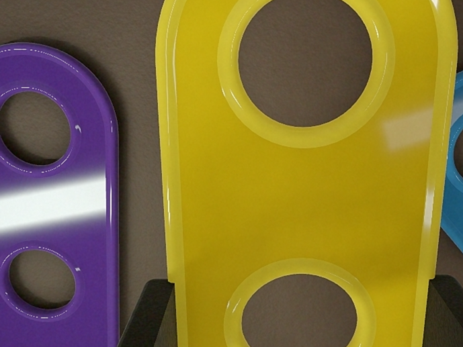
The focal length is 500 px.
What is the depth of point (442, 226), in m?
0.15
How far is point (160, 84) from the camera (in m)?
0.09
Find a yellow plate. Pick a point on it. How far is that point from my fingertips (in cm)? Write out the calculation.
Where the fingertips would meet: pixel (297, 309), depth ≈ 10.6 cm
Yellow plate: pixel (345, 186), depth ≈ 9.2 cm
Ahead = object depth - fingertip depth = 9.2 - 10.6 = -1.4 cm
Right of the fingertips ≈ 0.8 cm
Down from the fingertips ≈ -2.7 cm
Distance = √(ahead² + right² + down²) = √((-1.4)² + 0.8² + (-2.7)²) = 3.1 cm
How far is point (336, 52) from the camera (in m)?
0.15
